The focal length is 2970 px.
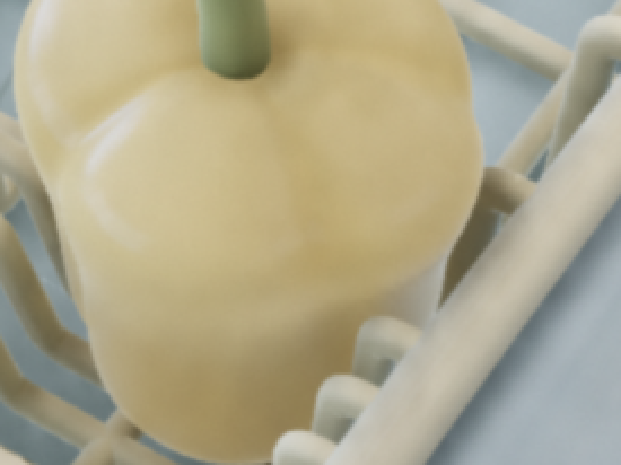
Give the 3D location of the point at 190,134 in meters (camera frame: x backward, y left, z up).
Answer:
(-0.310, 0.012, 0.010)

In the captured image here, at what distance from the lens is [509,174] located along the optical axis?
33.0cm

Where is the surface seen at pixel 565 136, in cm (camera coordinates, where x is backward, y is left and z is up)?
(-36.3, -3.1, 1.2)

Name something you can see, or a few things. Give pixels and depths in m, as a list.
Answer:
- yellow bell pepper [229, 89]: 0.313 m

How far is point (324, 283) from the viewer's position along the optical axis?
12.47 inches

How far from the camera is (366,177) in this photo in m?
0.312

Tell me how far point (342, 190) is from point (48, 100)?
0.111ft

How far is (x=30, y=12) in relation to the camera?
325mm

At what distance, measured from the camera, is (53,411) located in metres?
0.356

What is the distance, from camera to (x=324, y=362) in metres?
0.334

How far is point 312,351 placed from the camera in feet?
1.084

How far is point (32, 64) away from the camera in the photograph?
0.321 metres
